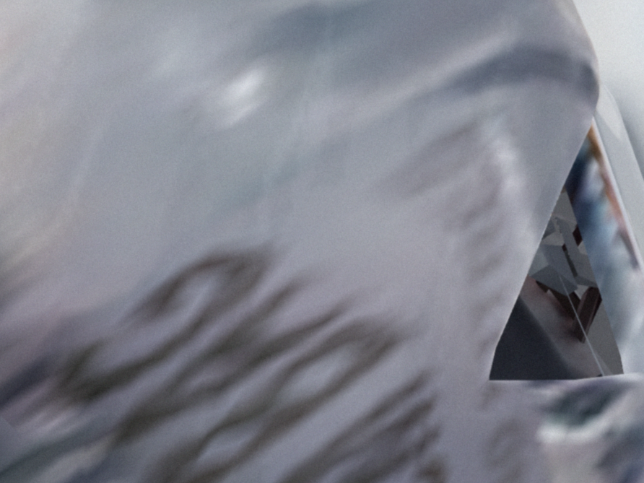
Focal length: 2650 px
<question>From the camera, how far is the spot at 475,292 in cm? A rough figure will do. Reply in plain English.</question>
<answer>The distance between the lens and the spot at 475,292 is 77 cm.</answer>
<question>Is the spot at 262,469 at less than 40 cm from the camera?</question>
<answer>no</answer>
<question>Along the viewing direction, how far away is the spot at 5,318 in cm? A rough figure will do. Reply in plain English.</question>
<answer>Seen from the camera, the spot at 5,318 lies at a depth of 76 cm.</answer>
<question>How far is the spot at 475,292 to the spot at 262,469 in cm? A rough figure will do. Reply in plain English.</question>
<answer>A straight line from the spot at 475,292 to the spot at 262,469 would be 8 cm long.</answer>
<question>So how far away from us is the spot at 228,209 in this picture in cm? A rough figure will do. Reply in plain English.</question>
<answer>The spot at 228,209 lies at roughly 77 cm from the camera.</answer>
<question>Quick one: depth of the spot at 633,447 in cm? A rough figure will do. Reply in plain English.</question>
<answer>In camera coordinates, the spot at 633,447 has a depth of 79 cm.</answer>
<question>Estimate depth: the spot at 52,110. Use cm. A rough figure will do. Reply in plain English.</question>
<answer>The distance from the camera to the spot at 52,110 is 77 cm.</answer>
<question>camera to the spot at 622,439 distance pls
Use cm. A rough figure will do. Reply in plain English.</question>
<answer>The z-distance from the camera to the spot at 622,439 is 79 cm.</answer>
